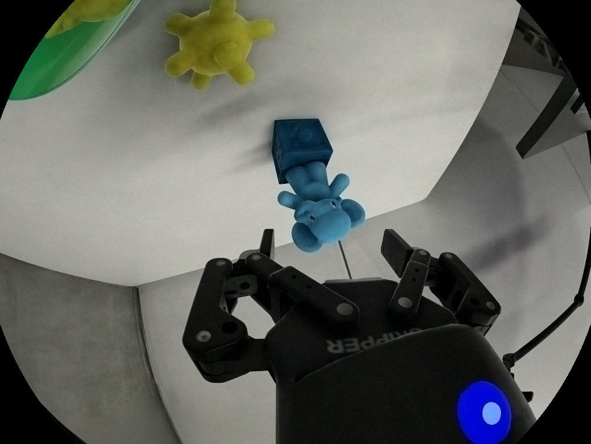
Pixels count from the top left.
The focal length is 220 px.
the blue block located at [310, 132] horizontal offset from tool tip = 7 mm to the left
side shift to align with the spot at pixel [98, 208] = 350 mm to the left
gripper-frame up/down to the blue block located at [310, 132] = 78 mm up
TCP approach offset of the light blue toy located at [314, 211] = 27 mm
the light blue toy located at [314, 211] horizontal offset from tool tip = 8 mm to the left
